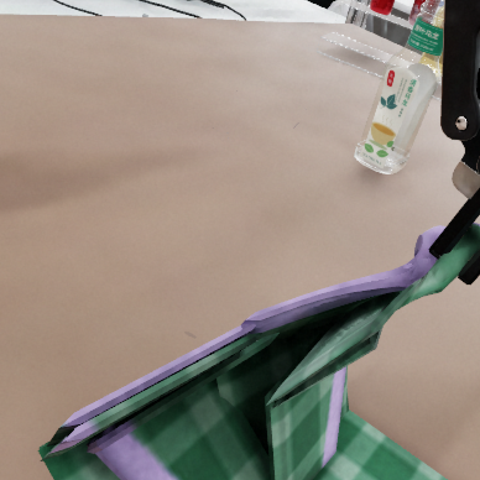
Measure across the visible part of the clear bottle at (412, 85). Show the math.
Physical span: about 6.8 cm
Endpoints: (382, 73), (433, 93)
Span in pixels = sqrt((433 - 382)^2 + (93 - 73)^2) = 55 px
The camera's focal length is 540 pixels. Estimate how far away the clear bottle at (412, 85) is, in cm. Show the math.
Distance from the camera = focal length * physical span / span in pixels = 540 * 6.8 / 55 = 66.8 cm
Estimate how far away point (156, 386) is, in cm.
18.7
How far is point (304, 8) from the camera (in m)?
1.492
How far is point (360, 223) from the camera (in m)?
0.563
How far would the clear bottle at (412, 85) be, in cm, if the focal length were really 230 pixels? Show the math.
Distance from the camera = focal length * physical span / span in pixels = 230 * 6.8 / 55 = 28.4 cm
